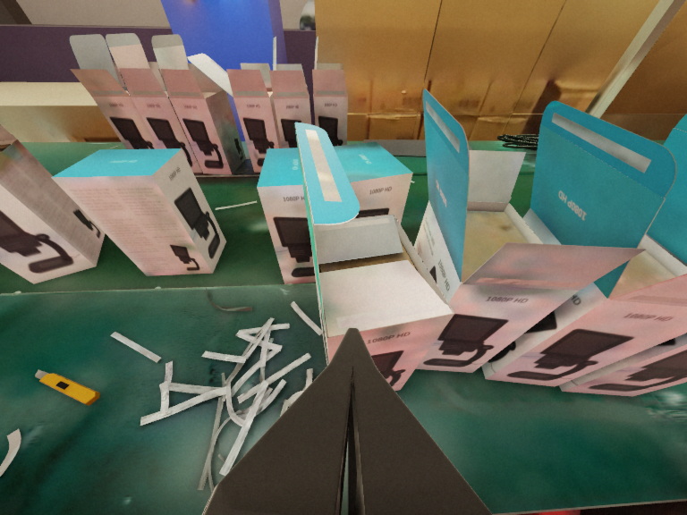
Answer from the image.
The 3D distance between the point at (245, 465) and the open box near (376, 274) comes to 187 millimetres.
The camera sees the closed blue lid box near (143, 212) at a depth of 394 millimetres.
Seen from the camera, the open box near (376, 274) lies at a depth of 218 millimetres.
